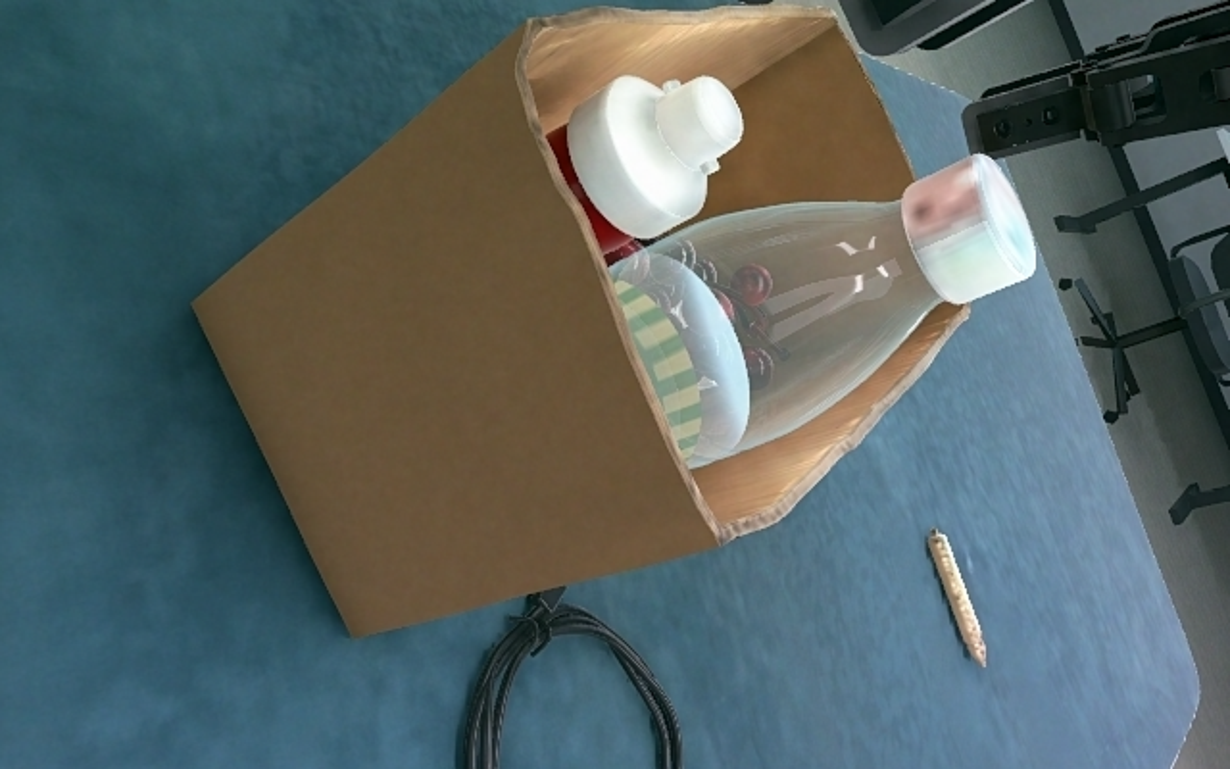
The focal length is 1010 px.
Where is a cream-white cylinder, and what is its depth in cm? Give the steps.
Pixel: (967, 633)
Opposite edges: (932, 528), (983, 667)
Size in the image = sqrt((983 - 932)^2 + (667 - 528)^2) = 148 px
Real size ≈ 9.6 cm
Distance = focal length * real size / size in the image = 1010 * 9.6 / 148 = 65.5 cm
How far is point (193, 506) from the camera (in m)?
0.306
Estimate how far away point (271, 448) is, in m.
0.325
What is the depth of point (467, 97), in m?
0.244
